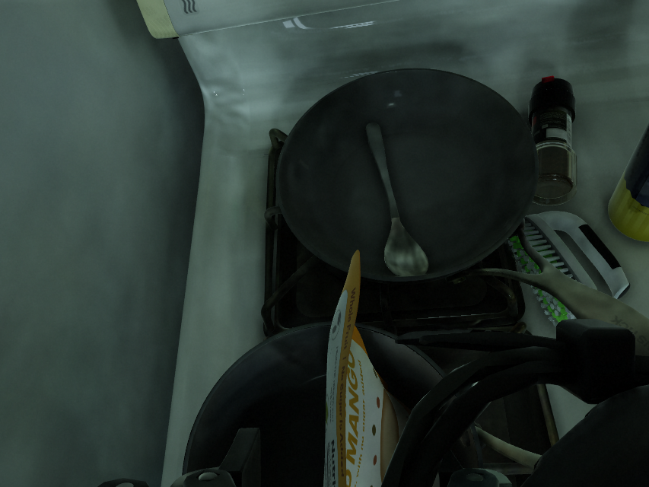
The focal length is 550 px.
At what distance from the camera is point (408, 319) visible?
0.458m

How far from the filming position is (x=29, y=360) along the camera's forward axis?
0.335m

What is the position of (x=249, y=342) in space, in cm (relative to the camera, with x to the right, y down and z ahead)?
(-6.5, 8.5, 47.4)

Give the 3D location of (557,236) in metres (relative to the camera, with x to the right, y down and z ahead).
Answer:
(0.187, -0.006, 0.435)

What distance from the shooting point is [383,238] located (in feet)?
1.474

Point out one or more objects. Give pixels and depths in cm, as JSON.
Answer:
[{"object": "spoon", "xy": [409, 254], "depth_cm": 43.7}, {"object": "grate", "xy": [269, 227], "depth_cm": 51.8}]

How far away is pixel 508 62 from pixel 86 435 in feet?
1.668

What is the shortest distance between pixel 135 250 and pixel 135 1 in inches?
9.68

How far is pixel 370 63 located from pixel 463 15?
0.102 metres

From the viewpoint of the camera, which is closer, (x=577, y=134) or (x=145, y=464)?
(x=145, y=464)

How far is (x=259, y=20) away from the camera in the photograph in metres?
0.480

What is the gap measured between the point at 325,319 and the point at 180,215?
0.676 feet

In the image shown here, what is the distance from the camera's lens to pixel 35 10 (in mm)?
376

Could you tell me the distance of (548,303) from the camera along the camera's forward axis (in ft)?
1.393

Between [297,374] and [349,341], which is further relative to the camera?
[297,374]

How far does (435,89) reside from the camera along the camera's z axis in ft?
1.587

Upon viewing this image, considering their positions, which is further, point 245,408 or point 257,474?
point 245,408

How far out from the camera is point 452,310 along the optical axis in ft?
1.555
